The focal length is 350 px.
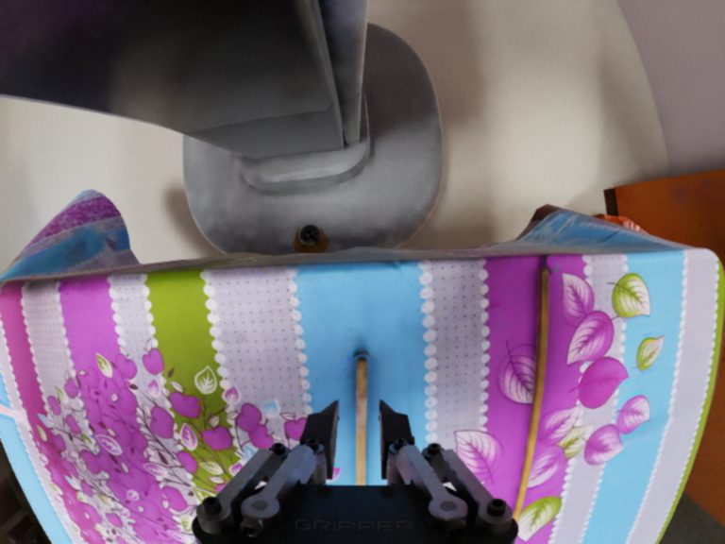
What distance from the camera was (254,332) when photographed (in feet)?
0.677

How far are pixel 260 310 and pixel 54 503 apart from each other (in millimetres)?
368

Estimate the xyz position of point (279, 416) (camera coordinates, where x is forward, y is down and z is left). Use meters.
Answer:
(0.211, 0.094, 0.053)

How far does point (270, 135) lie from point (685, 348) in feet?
1.588

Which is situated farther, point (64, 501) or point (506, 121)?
point (506, 121)

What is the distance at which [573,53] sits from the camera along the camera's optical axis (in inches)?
33.37

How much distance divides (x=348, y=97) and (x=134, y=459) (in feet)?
1.205

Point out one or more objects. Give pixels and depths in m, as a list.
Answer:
- brown wooden chopstick (546, 289): 0.198 m
- tan wooden chopstick (362, 415): 0.203 m

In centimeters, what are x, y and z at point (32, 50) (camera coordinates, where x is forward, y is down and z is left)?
(7.0, -8.2, 12.2)

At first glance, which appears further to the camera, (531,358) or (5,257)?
(5,257)

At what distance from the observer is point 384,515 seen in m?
0.085

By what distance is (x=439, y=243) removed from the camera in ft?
2.963

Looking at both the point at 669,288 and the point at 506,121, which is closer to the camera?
the point at 669,288

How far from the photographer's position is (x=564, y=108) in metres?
0.867

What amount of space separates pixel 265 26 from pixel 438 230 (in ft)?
2.684

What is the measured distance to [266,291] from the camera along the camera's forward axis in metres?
0.204

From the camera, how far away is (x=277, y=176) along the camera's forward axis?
55.7 cm

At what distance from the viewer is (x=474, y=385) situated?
210 millimetres
